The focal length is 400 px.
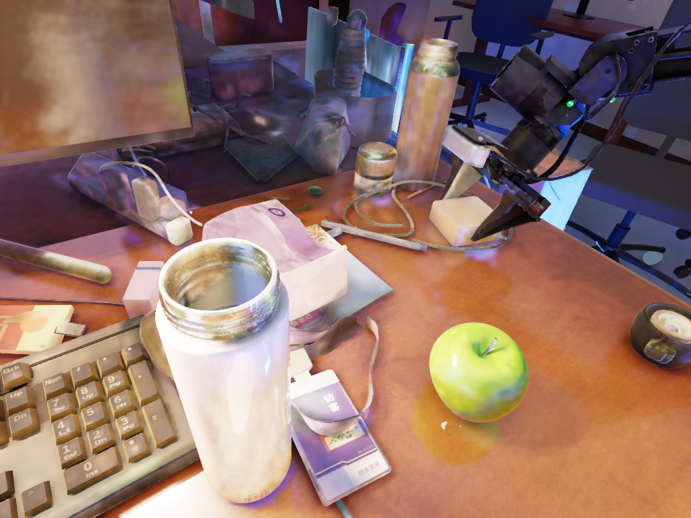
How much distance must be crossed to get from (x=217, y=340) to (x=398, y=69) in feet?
2.710

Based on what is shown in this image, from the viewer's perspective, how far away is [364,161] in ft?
2.009

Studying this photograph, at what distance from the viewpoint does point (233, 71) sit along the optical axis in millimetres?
895

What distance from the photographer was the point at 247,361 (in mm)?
190

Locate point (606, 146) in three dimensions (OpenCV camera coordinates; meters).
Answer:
(1.050, -0.451, 1.626)

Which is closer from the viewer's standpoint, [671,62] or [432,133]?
[671,62]

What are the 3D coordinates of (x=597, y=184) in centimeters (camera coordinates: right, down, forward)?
(85.7, -25.3, 137.6)

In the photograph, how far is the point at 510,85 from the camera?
494mm

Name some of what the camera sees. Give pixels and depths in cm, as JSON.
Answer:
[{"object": "black bottle cap", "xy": [664, 348], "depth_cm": 39.0}, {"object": "id badge", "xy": [347, 469], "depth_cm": 30.9}, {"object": "brown thermos bottle", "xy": [436, 68], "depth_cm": 54.5}, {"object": "pen", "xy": [379, 237], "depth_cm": 54.4}, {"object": "green apple", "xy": [497, 378], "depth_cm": 30.8}]

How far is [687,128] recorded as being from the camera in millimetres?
1499

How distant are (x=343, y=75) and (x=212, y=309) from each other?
2.198 ft

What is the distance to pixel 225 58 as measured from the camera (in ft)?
2.867

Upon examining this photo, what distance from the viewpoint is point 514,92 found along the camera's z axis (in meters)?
0.497

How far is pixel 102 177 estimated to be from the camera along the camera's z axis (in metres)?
0.496

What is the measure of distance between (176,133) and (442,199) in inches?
14.51

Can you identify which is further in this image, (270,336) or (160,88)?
(160,88)

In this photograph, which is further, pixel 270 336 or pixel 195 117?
pixel 195 117

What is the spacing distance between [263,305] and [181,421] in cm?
18.8
